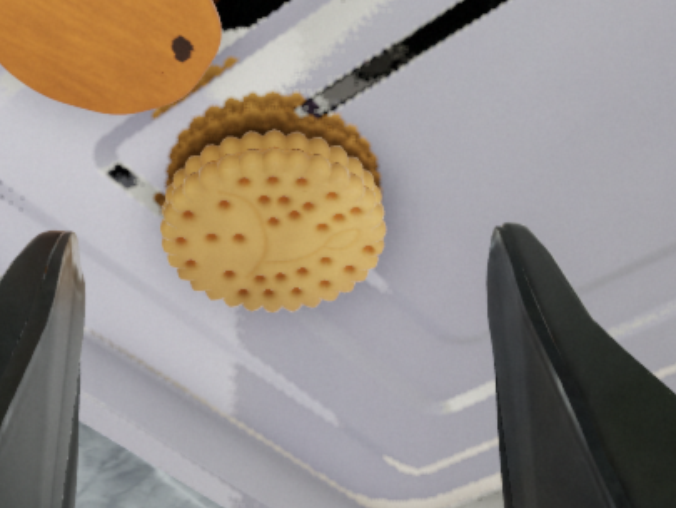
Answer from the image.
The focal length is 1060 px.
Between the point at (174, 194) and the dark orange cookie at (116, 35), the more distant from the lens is the point at (174, 194).
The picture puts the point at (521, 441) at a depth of 14.4 cm.
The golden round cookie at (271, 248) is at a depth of 22.7 cm.
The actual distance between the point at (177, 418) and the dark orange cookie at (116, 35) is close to 13.1 cm.
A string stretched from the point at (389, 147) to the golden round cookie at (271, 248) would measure 3.3 cm.
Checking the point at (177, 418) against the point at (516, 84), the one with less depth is the point at (516, 84).
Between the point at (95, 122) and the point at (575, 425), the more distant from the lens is the point at (95, 122).
